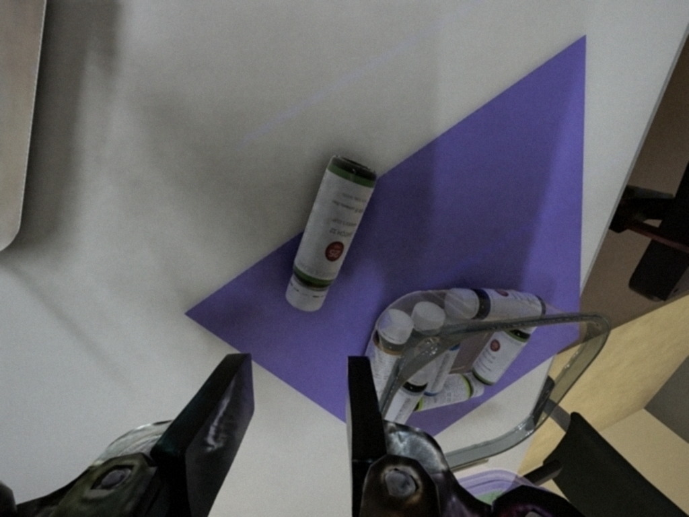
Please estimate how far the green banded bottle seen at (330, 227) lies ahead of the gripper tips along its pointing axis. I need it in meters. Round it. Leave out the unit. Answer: 0.05
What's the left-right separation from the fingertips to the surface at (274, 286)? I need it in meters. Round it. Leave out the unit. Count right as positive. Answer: -0.03
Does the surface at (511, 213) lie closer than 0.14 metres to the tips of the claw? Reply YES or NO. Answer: NO.
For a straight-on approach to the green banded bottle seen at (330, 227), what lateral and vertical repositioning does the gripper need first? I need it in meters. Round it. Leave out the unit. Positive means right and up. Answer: (0.01, 0.05)
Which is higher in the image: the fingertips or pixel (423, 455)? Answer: The fingertips.
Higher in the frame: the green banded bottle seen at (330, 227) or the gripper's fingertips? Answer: The green banded bottle seen at (330, 227).
